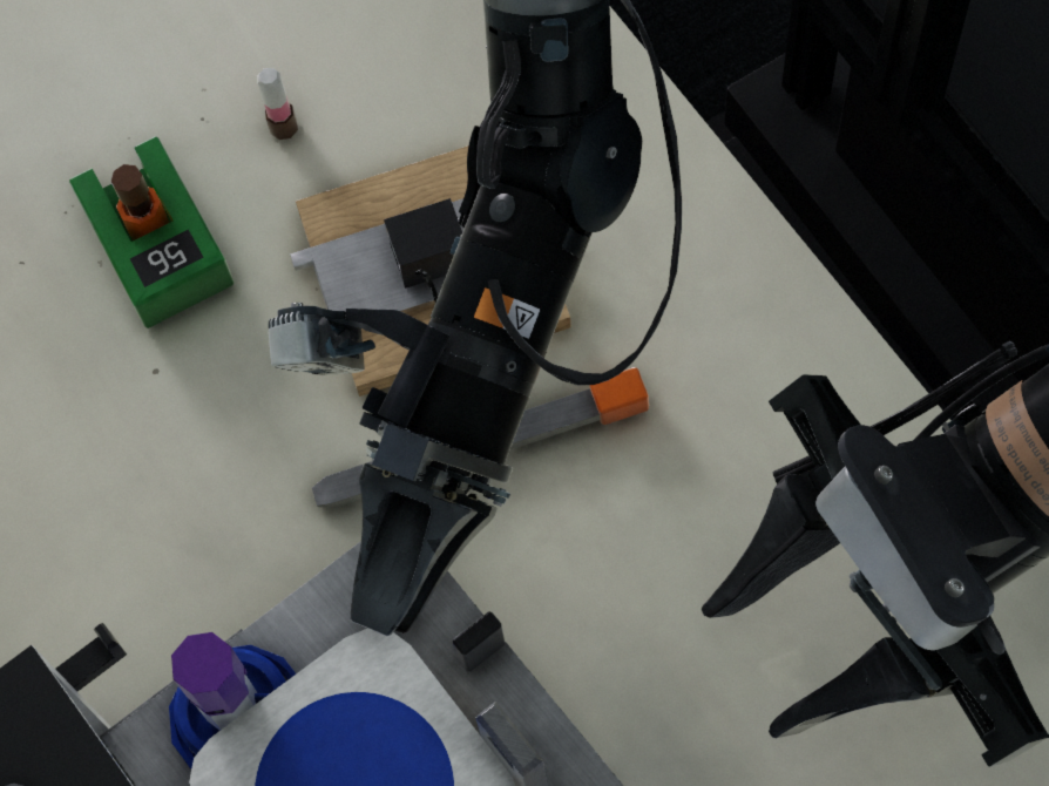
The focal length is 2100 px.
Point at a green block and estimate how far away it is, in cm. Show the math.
Position in the image: (180, 256)
Opposite edges: (106, 255), (197, 208)
Apparent span = √((197 − 106)² + (255 − 208)²) = 102 px
True span ≈ 5.6 cm
Depth = focal length × true span ÷ apparent span = 2100 × 5.6 ÷ 102 = 115.3 cm
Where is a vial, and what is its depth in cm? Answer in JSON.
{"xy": [129, 189], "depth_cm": 112.4}
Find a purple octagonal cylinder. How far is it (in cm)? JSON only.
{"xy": [193, 662], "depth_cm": 93.4}
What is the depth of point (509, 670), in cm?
101.5
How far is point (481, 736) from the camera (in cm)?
96.1
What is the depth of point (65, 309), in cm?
118.1
